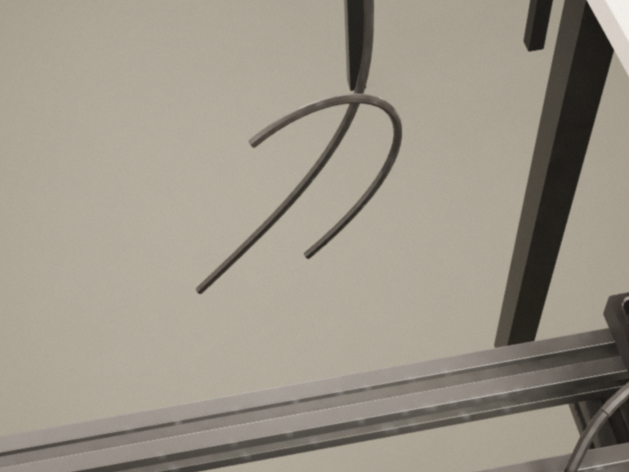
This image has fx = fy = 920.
Estimate how far from the lens the grey cable located at (586, 439) is.
(A) 47.0 cm
(B) 135.4 cm
(C) 79.8 cm
(D) 229.8 cm
=> (A) 47.0 cm
Which is closer to where the photo was taken from, the point at (142, 465) or the point at (546, 97)?
(A) the point at (546, 97)
(B) the point at (142, 465)
=> (B) the point at (142, 465)
For my depth test, please say which of the point at (565, 150) and the point at (74, 455) is the farther object.
(A) the point at (74, 455)
(B) the point at (565, 150)
=> (B) the point at (565, 150)
How far off is the point at (37, 469) from whoever took this picture?
(A) 33.0 cm
(B) 51.2 cm
(C) 21.3 cm
=> (B) 51.2 cm
The point at (143, 454) is how far from the camera?
(A) 32.1 cm
(B) 51.4 cm
=> (B) 51.4 cm
